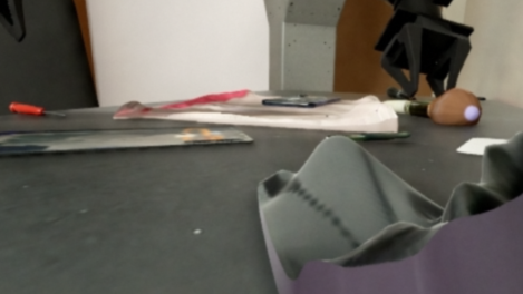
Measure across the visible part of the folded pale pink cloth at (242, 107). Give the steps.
Actual span ≈ 25.5 cm
Endpoints: (129, 102), (396, 115)
Apparent span = √((396 − 129)² + (115 − 102)²) = 267 px
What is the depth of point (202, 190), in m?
0.13
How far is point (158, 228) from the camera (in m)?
0.10
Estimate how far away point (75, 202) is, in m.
0.12
